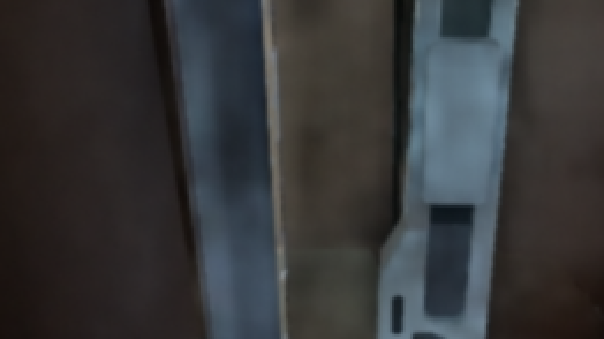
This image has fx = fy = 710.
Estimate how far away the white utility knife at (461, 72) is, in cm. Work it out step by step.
Physical span ≈ 1.8 cm
Edge pixels: (413, 68), (509, 77)
Span in pixels = √((509 - 413)² + (77 - 68)²) = 96 px
Depth = focal length × physical span / span in pixels = 710 × 1.8 / 96 = 13.3 cm
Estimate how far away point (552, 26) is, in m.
0.142
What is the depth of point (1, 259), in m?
0.096
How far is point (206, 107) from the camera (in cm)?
7.8
